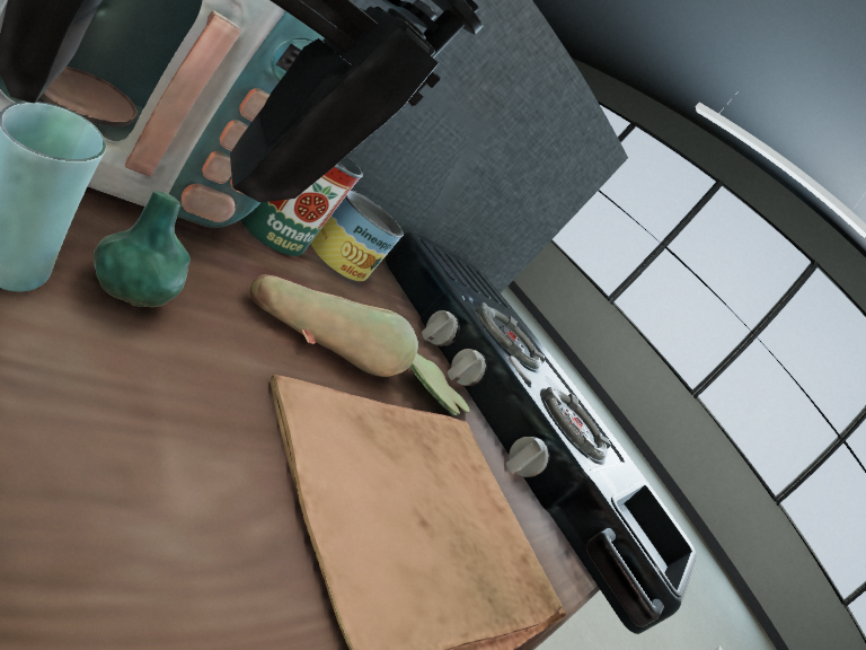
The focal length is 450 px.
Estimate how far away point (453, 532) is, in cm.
22.0
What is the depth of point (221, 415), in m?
0.18
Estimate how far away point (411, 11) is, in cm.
8.3
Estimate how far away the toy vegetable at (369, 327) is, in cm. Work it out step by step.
Physical size ≈ 4.0 cm
Edges: (351, 364), (379, 308)
Apparent size = √((379 - 351)² + (364 - 308)²) = 63 px
Depth = focal length × physical size / apparent size = 450 × 4.0 / 63 = 28.6 cm
